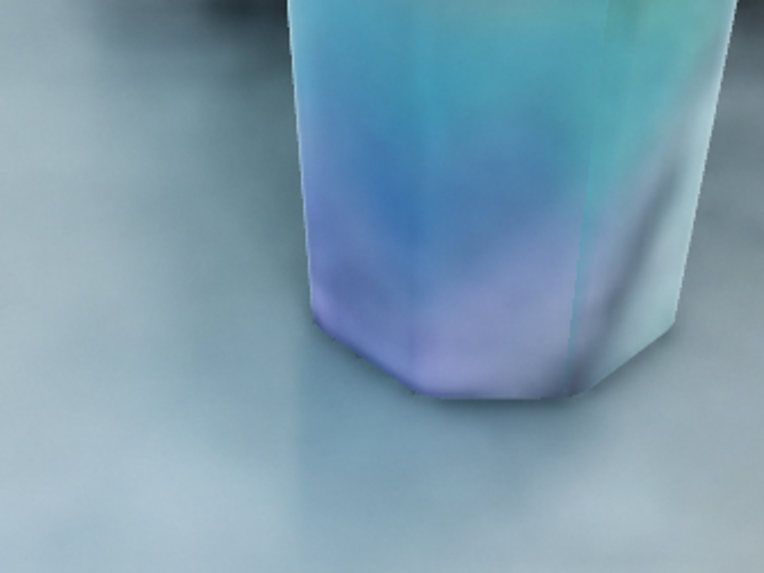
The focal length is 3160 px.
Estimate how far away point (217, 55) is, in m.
1.81
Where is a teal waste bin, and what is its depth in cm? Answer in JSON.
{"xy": [489, 69], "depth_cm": 143.4}
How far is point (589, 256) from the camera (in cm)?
151.6
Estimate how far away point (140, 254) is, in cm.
167.9
